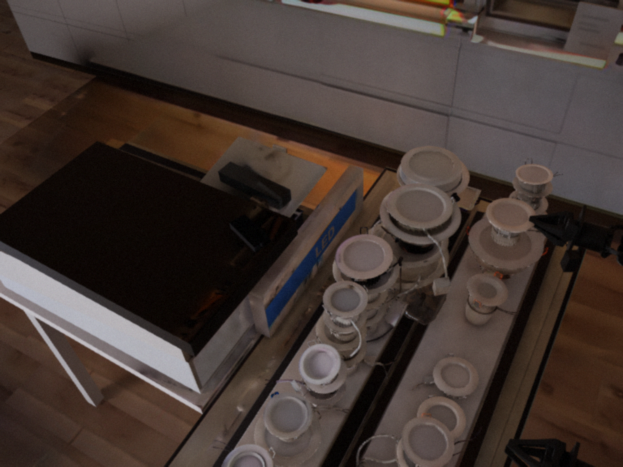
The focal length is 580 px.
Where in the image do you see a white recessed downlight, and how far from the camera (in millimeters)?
(504, 224), 1276 millimeters

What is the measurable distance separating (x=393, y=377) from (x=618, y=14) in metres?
1.781

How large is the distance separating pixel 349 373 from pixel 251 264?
0.335 m

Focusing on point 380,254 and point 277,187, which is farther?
point 277,187

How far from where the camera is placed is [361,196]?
67.81 inches

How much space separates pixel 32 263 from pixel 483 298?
1006 mm

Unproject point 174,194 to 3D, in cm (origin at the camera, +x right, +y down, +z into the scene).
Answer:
(-32.6, -9.1, 138.9)

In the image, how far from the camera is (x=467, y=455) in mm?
1190

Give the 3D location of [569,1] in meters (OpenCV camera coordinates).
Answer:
(1.071, -0.966, 2.432)

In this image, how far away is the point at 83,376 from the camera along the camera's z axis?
211.9 cm

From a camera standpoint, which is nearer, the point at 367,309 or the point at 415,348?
the point at 367,309

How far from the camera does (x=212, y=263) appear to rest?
4.041ft

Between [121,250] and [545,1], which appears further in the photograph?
[545,1]

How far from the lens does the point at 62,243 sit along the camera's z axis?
129.8 cm

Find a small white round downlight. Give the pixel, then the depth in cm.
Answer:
(466, 379), 122.8 cm

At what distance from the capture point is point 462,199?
5.592 feet

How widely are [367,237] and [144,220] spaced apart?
510mm

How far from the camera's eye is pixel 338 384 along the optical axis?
117.4 cm

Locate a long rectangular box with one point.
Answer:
(308, 239)

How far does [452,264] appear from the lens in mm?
1547
